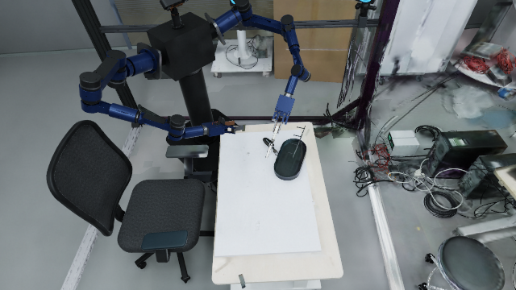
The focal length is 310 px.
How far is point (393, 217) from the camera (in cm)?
225.3
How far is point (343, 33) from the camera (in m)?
2.88
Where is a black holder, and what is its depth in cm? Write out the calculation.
Location: (285, 171)
Endpoints: (279, 148), (305, 156)
Size in pixels = √((305 − 279)² + (156 − 148)²) = 27 px
True size ≈ 16.3 cm
Distance = focal length × true size / size in pixels = 310 × 16.3 / 27 = 187.1 cm
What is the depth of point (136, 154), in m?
2.78
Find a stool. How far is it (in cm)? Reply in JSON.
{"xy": [456, 254], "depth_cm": 160.6}
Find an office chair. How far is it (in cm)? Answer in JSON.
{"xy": [160, 213], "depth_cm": 187.1}
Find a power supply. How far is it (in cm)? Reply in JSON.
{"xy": [405, 148], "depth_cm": 252.3}
